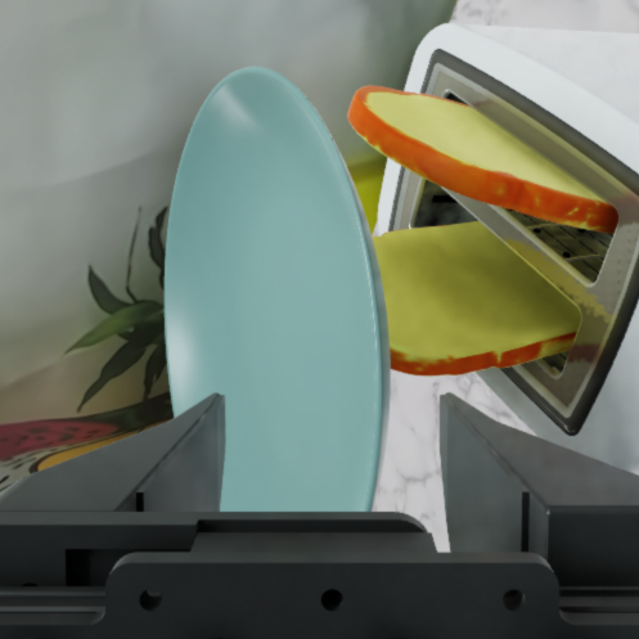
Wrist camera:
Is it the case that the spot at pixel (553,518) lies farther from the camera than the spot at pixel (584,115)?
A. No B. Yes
A
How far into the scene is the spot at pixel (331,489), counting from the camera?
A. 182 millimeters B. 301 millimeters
B
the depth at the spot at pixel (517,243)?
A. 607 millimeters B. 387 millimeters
B
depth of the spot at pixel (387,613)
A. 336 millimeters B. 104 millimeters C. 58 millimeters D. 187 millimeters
B
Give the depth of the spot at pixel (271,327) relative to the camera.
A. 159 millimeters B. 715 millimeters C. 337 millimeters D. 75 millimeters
C
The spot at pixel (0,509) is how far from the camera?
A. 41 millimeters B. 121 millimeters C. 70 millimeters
B
